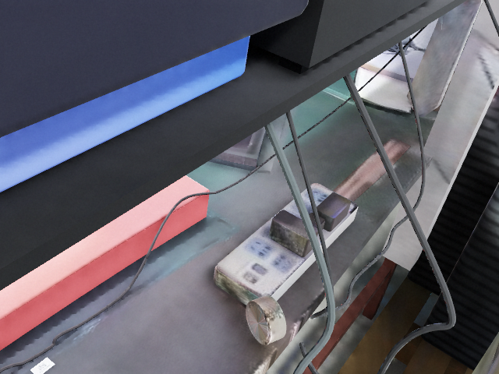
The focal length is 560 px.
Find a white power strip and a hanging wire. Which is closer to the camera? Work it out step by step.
White power strip: pixel (247, 284), depth ≈ 74.8 cm
Hanging wire: pixel (401, 343), depth ≈ 56.1 cm
Compare the depths: 56.1 < 74.8
Answer: hanging wire
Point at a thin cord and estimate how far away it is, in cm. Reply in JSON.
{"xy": [133, 280], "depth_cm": 74.8}
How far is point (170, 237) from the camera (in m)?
0.838
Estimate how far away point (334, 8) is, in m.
0.396
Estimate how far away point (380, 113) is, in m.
1.265
